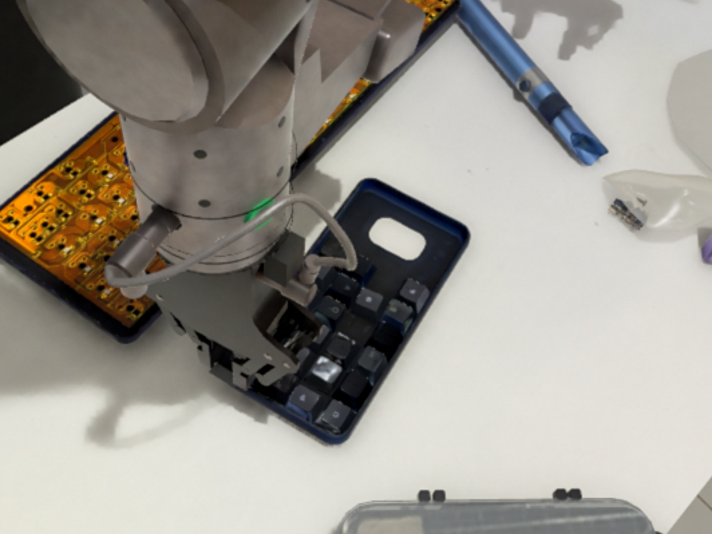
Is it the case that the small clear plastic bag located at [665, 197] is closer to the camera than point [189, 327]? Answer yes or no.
No
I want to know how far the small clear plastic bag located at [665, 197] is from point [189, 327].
Approximately 31.8 cm
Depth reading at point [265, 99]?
Approximately 26.9 cm
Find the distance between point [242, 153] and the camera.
Approximately 27.2 cm
